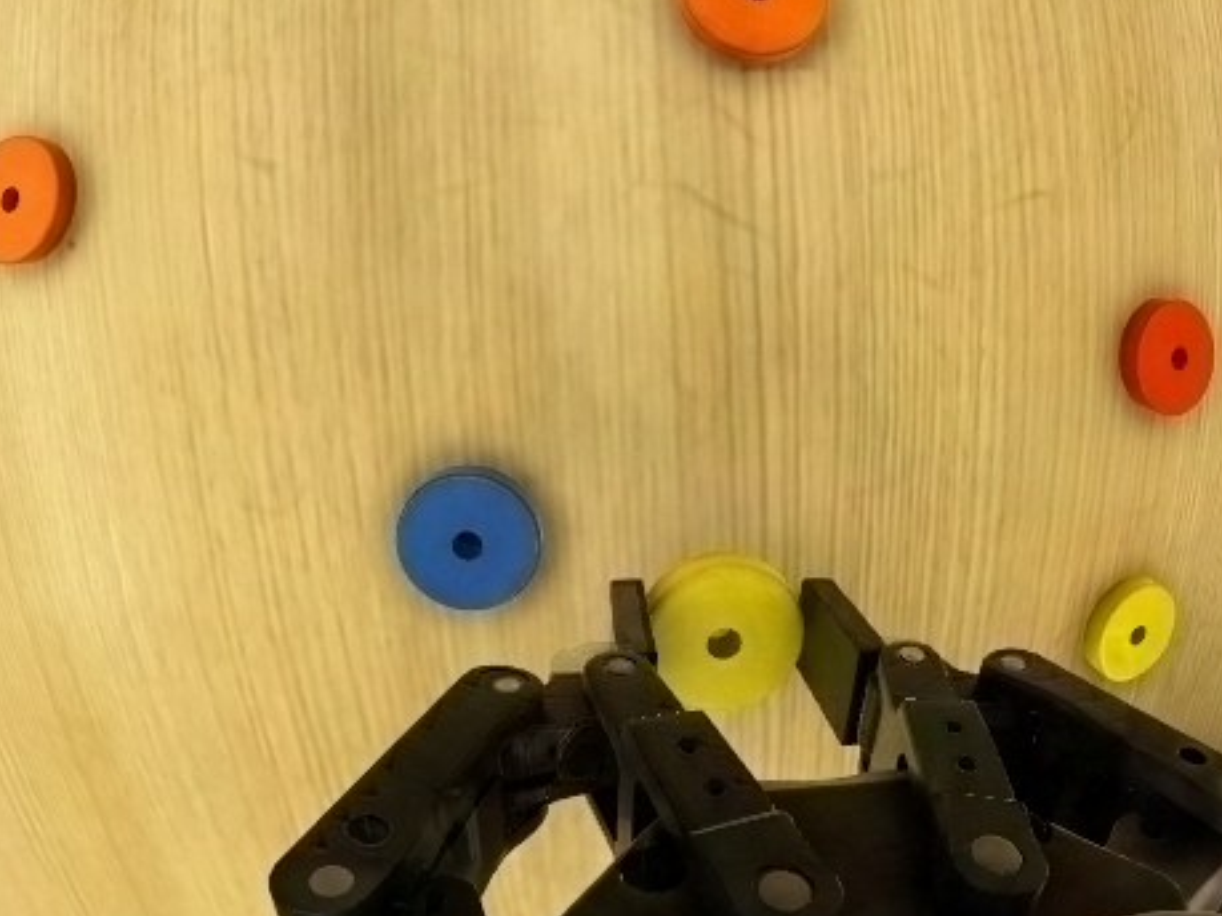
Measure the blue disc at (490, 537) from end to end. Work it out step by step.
Actual span ≈ 3.7 cm
Opposite edges: (397, 537), (542, 537)
Span in pixels = 542 − 397 = 145 px
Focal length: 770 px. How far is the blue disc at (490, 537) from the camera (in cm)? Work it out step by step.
Depth = focal length × actual span / span in pixels = 770 × 3.7 / 145 = 19.6 cm
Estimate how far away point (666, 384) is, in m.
0.192
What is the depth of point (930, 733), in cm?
9.6
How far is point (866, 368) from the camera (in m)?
0.194
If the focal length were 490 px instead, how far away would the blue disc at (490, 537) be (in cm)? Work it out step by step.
Depth = focal length × actual span / span in pixels = 490 × 3.7 / 145 = 12.5 cm
